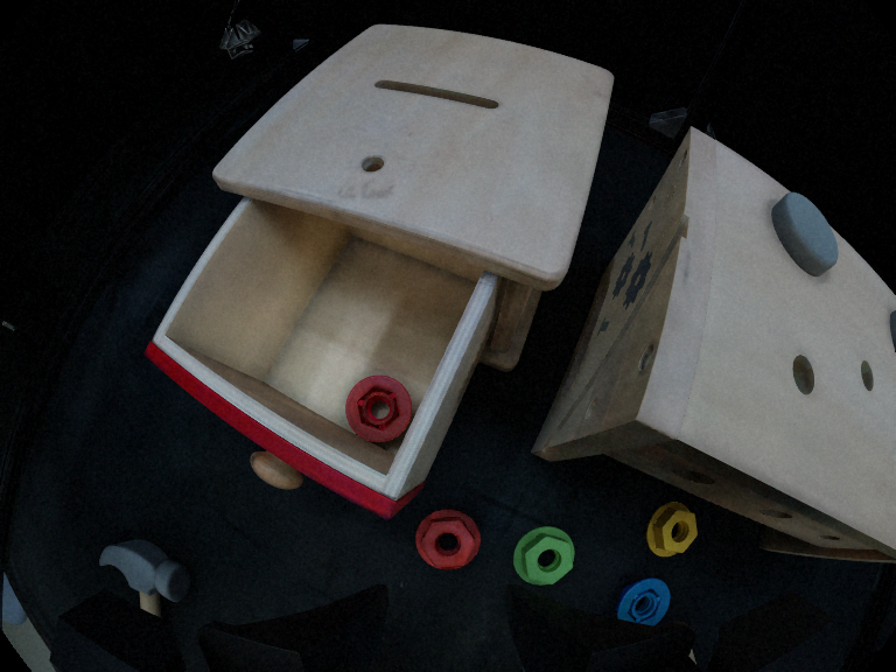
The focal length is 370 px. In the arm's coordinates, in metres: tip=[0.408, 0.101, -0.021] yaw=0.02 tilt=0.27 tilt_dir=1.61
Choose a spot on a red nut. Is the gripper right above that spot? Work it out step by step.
Red nut: at (440, 523)
Where the gripper would land: (447, 566)
Gap right in the picture ≈ -0.004 m
Gap up in the picture ≈ 0.024 m
Picture right, in the arm's axes = (cos(yaw), sin(yaw)) = (cos(0.02), sin(0.02)) = (1.000, 0.020)
Picture up, in the arm's axes = (-sin(yaw), cos(yaw)) = (-0.020, 1.000)
Move = gap right × picture right + gap up × picture up = -0.004 × (1.000, 0.020) + 0.024 × (-0.020, 1.000) = (-0.004, 0.024) m
Goal = tip + move = (0.408, 0.101) + (-0.004, 0.024) = (0.404, 0.125) m
Distance to move = √((-0.004)² + 0.024²) = 0.024 m
Lined up (within 0.02 m)? 0.024 ≥ 0.02, so no
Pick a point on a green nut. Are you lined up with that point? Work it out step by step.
Green nut: at (529, 545)
Where the gripper would land: (447, 566)
Gap right in the picture ≈ 0.042 m
Gap up in the picture ≈ 0.008 m
Picture right, in the arm's axes = (cos(yaw), sin(yaw)) = (cos(0.02), sin(0.02)) = (1.000, 0.020)
Picture up, in the arm's axes = (-sin(yaw), cos(yaw)) = (-0.020, 1.000)
Move = gap right × picture right + gap up × picture up = 0.042 × (1.000, 0.020) + 0.008 × (-0.020, 1.000) = (0.042, 0.009) m
Goal = tip + move = (0.408, 0.101) + (0.042, 0.009) = (0.450, 0.110) m
Distance to move = √(0.042² + 0.009²) = 0.043 m
Lined up (within 0.02 m)? 0.043 ≥ 0.02, so no
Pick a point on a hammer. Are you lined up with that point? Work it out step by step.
Hammer: at (155, 567)
Where the gripper would land: (447, 566)
Gap right in the picture ≈ -0.177 m
Gap up in the picture ≈ -0.029 m
Picture right, in the arm's axes = (cos(yaw), sin(yaw)) = (cos(0.02), sin(0.02)) = (1.000, 0.020)
Picture up, in the arm's axes = (-sin(yaw), cos(yaw)) = (-0.020, 1.000)
Move = gap right × picture right + gap up × picture up = -0.177 × (1.000, 0.020) + (-0.029) × (-0.020, 1.000) = (-0.176, -0.033) m
Goal = tip + move = (0.408, 0.101) + (-0.176, -0.033) = (0.232, 0.068) m
Distance to move = √((-0.176)² + (-0.033)²) = 0.179 m
Lined up (within 0.02 m)? 0.179 ≥ 0.02, so no
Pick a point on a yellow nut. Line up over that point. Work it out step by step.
Yellow nut: at (662, 545)
Where the gripper would land: (447, 566)
Gap right in the picture ≈ 0.121 m
Gap up in the picture ≈ -0.002 m
Picture right, in the arm's axes = (cos(yaw), sin(yaw)) = (cos(0.02), sin(0.02)) = (1.000, 0.020)
Picture up, in the arm's axes = (-sin(yaw), cos(yaw)) = (-0.020, 1.000)
Move = gap right × picture right + gap up × picture up = 0.121 × (1.000, 0.020) + (-0.002) × (-0.020, 1.000) = (0.121, 0.000) m
Goal = tip + move = (0.408, 0.101) + (0.121, 0.000) = (0.529, 0.101) m
Distance to move = √(0.121² + 0.000²) = 0.121 m
Lined up before the move (within 0.02 m)? 0.121 ≥ 0.02, so no
